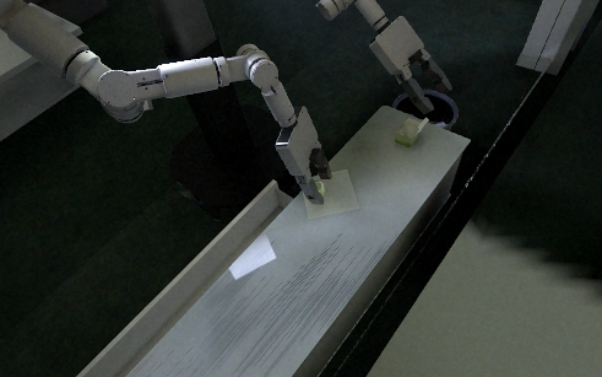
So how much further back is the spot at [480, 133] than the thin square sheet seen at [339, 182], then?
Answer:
2.0 ft
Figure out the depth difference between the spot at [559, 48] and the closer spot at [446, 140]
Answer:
2.1 ft
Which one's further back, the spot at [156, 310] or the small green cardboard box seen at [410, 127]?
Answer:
the small green cardboard box seen at [410, 127]
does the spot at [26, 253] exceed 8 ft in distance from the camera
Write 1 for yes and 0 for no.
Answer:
0
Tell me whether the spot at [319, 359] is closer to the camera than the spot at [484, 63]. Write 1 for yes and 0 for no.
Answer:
1
